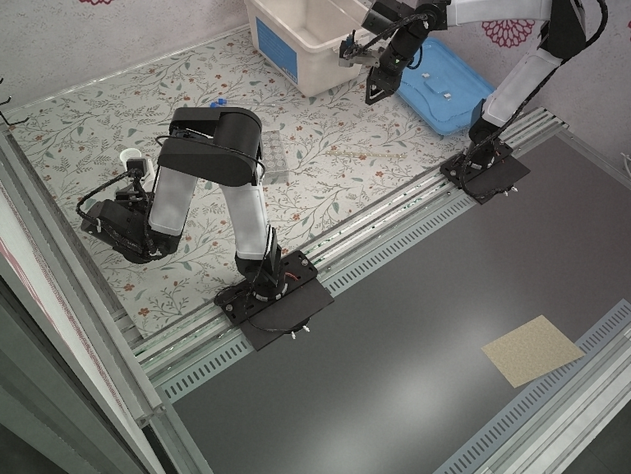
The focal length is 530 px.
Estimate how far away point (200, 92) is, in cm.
136.0
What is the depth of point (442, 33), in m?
1.587
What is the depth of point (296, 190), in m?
1.193
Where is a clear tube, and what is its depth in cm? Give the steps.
Position in the image: (228, 101)
Edges: (222, 101), (281, 105)
Span in pixels = √((281 − 222)² + (105 − 101)²) = 59 px
Actual span ≈ 14.8 cm
Depth = focal length × actual span ÷ span in pixels = 530 × 14.8 ÷ 59 = 132.9 cm
